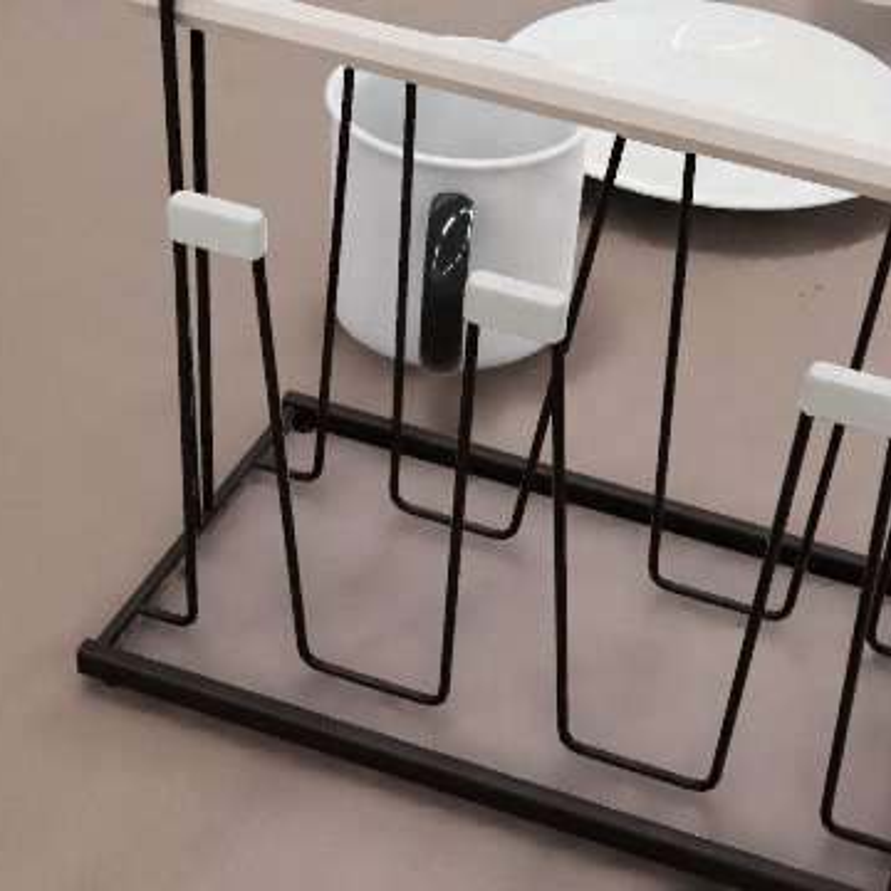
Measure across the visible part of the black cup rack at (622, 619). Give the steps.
True size ≈ 18.8 cm
Opposite edges: (494, 808), (648, 87)
Size in pixels = sqrt((648 - 494)^2 + (808 - 87)^2) = 737 px
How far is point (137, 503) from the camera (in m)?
0.56
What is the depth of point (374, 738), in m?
0.48
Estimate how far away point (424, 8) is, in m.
0.86
